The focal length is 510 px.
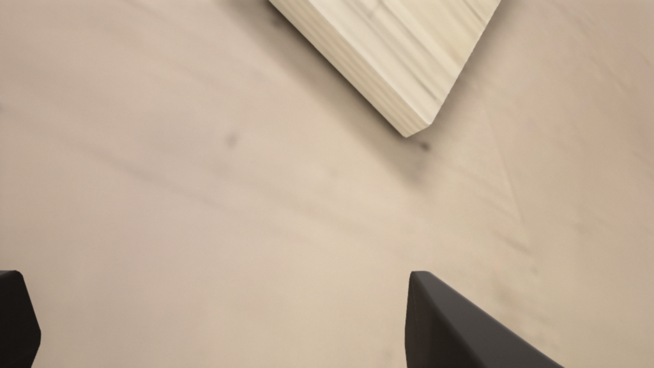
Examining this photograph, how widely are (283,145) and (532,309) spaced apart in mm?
164

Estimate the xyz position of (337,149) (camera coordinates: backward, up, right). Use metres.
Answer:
(-0.235, 0.016, 0.005)

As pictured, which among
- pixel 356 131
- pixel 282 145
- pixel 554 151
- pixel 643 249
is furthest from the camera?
pixel 643 249

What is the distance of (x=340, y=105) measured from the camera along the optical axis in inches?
9.55

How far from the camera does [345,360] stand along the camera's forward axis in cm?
21.0

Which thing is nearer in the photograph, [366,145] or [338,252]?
[338,252]

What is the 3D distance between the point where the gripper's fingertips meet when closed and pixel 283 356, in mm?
124

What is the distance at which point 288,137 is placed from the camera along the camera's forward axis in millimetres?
223

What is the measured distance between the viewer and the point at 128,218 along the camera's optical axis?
0.18m

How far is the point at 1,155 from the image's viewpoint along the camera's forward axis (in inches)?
6.44

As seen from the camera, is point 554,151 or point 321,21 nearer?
point 321,21

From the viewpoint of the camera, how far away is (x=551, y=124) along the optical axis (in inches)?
13.04

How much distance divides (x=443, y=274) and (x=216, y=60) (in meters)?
0.14

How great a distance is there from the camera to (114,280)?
0.563ft

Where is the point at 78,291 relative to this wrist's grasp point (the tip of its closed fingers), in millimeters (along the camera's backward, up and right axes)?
(-84, -16, -63)

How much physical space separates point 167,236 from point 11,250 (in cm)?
4.8

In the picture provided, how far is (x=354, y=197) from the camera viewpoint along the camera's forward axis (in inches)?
9.18

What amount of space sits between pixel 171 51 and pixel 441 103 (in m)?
0.13

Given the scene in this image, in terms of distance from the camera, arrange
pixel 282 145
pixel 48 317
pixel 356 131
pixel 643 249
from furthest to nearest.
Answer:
1. pixel 643 249
2. pixel 356 131
3. pixel 282 145
4. pixel 48 317

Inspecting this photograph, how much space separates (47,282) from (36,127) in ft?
0.17

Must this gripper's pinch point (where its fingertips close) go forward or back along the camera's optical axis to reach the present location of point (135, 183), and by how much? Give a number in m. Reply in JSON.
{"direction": "forward", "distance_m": 0.102}

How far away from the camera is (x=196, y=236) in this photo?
19.0cm

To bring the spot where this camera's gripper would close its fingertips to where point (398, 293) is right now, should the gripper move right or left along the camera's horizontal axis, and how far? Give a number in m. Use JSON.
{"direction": "right", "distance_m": 0.049}

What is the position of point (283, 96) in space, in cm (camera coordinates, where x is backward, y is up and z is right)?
(-22.7, 3.9, -1.9)

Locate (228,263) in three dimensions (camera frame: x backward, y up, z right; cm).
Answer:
(-19.4, -3.0, -3.7)

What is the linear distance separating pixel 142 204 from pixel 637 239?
0.33m

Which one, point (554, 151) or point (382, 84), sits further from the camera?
point (554, 151)
